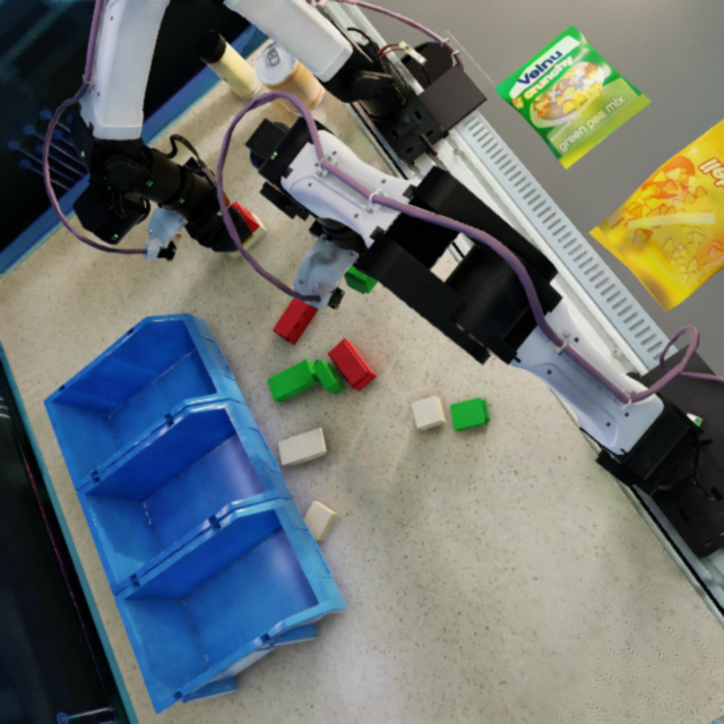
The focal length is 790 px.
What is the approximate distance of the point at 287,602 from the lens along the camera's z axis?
3.284ft

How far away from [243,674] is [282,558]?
0.504 feet

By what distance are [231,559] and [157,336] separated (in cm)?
32.1

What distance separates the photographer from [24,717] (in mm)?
961

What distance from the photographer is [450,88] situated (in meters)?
1.073

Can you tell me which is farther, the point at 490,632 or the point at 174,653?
the point at 174,653

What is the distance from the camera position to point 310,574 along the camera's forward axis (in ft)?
3.045

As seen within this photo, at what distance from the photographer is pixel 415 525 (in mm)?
956

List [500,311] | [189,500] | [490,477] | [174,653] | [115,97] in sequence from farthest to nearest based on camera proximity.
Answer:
[189,500], [174,653], [490,477], [115,97], [500,311]

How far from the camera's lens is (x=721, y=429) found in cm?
83.2

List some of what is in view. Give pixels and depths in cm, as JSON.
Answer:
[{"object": "block", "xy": [293, 453], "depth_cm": 102.3}, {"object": "blue container", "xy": [229, 449], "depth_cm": 109.2}, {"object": "small green toy brick", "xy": [325, 372], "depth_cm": 102.2}]

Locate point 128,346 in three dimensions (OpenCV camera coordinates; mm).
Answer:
(-322, -21, 1086)

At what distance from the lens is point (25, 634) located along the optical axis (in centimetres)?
104.3

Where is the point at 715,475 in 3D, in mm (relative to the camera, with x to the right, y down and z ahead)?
(366, 118, 815)

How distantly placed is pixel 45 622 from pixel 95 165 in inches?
24.65

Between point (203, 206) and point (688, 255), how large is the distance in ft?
1.956

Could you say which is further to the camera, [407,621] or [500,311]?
[407,621]

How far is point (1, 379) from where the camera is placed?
1.342m
